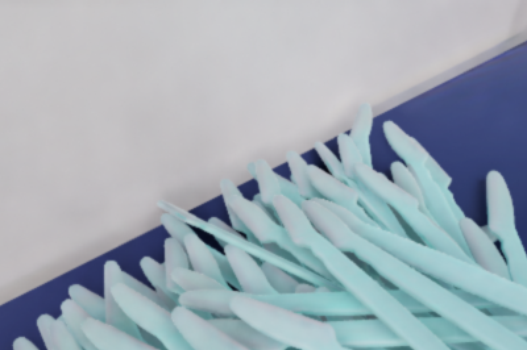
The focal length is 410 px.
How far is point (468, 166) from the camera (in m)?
0.24
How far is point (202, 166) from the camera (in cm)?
28.0
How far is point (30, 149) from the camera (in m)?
0.22
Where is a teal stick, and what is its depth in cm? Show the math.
Pixel: (356, 336)
Edges: (367, 320), (367, 347)
Apparent size = 347 - 320 = 27 px
Physical size ≈ 1.0 cm
Depth = focal length * physical size / apparent size = 410 * 1.0 / 27 = 15.2 cm
